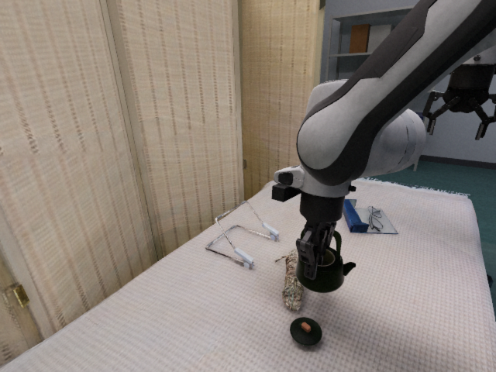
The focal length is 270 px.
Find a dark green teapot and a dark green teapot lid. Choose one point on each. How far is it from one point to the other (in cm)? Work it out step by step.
Dark green teapot: pixel (325, 280), depth ~ 51.1 cm
Dark green teapot lid: pixel (309, 332), depth ~ 51.3 cm
Gap in the image plane ~ 10.5 cm
Depth gap = 51.3 - 51.1 = 0.2 cm
Distance = sqrt(gap in the image plane**2 + depth gap**2) = sqrt(10.5**2 + 0.2**2) = 10.5 cm
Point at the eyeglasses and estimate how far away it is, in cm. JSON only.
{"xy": [373, 221], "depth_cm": 86.6}
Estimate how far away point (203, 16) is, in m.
0.88
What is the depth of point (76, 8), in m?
0.62
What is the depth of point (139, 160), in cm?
87.9
